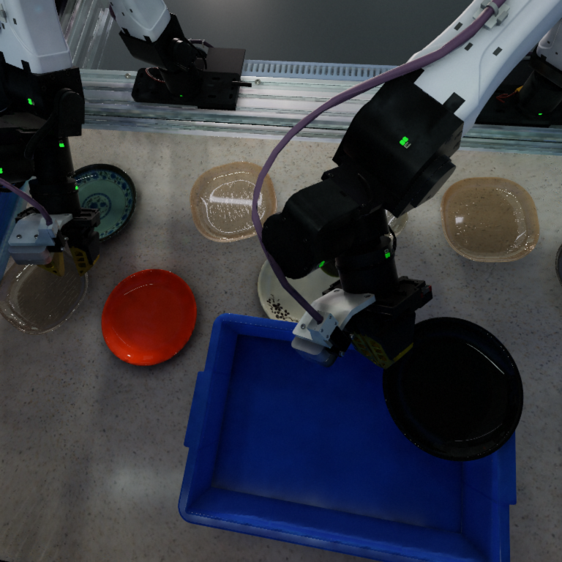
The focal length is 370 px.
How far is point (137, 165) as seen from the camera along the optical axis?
674mm

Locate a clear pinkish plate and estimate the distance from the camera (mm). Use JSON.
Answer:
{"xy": [486, 229], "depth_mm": 586}

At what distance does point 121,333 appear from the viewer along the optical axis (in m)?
0.585

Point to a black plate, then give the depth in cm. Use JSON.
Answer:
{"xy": [446, 404], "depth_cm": 41.4}

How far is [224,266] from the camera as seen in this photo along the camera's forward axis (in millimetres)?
608

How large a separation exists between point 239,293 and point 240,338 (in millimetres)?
73

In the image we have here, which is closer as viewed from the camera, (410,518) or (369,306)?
(369,306)

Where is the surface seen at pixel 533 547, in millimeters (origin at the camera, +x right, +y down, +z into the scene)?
(320, 338, 472)

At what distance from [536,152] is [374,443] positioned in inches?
21.84

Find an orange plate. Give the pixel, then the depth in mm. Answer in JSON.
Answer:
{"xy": [162, 320], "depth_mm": 587}

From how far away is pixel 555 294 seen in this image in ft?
1.818

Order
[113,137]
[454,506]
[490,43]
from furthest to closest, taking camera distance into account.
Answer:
[113,137] → [454,506] → [490,43]

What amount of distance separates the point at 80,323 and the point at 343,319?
1.526 ft

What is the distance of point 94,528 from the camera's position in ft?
1.701

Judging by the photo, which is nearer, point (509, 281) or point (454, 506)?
point (454, 506)

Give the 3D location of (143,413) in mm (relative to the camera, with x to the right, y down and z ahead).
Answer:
(-204, 197, 555)

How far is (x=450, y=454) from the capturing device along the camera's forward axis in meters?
0.389

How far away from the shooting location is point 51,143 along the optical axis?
0.472 m

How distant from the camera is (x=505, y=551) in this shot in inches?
15.40

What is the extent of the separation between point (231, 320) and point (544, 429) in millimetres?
449
